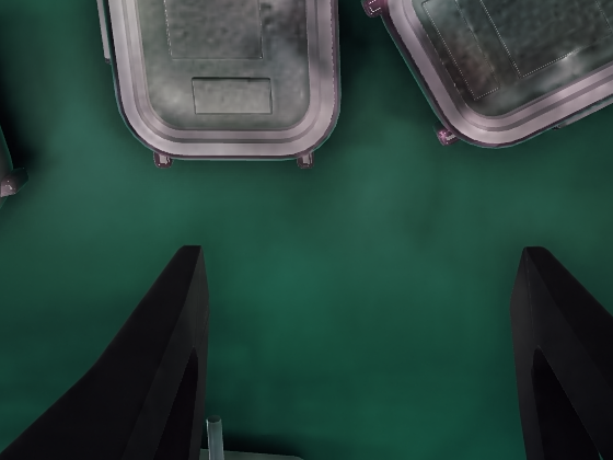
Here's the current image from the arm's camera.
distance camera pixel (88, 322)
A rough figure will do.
16 cm
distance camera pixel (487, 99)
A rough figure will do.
14 cm
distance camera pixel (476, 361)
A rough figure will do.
17 cm
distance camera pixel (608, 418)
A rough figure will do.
9 cm
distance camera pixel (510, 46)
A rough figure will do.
13 cm
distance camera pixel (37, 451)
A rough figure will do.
8 cm
